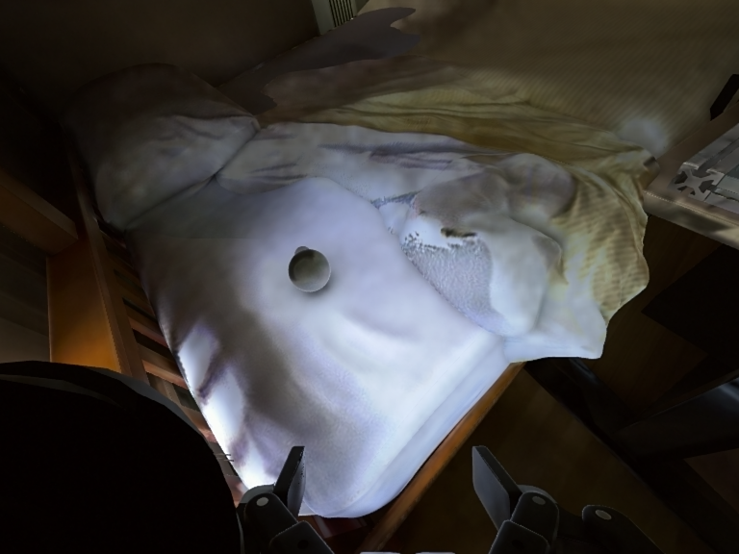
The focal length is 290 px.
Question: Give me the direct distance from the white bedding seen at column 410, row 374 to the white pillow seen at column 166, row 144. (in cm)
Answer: about 76.0 cm

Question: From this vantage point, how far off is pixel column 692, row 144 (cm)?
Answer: about 42.0 cm

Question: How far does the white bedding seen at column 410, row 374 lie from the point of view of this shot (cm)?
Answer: about 33.1 cm

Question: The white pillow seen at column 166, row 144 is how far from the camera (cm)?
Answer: about 66.8 cm

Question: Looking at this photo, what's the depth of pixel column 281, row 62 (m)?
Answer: about 1.261 m

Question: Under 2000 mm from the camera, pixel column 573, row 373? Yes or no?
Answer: yes

